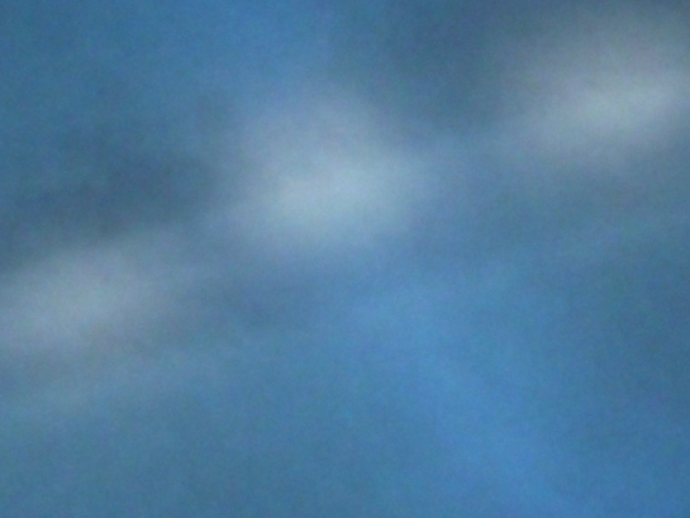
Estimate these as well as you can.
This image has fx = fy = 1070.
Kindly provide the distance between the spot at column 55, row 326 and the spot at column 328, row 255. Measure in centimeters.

25.5 cm

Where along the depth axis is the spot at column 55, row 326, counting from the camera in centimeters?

99.8 cm

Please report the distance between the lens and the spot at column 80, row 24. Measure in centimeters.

104.8 cm

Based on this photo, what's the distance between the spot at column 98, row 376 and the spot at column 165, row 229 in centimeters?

14.5 cm

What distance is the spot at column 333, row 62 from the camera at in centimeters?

101.0 cm

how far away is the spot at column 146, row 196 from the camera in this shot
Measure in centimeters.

100.9 cm

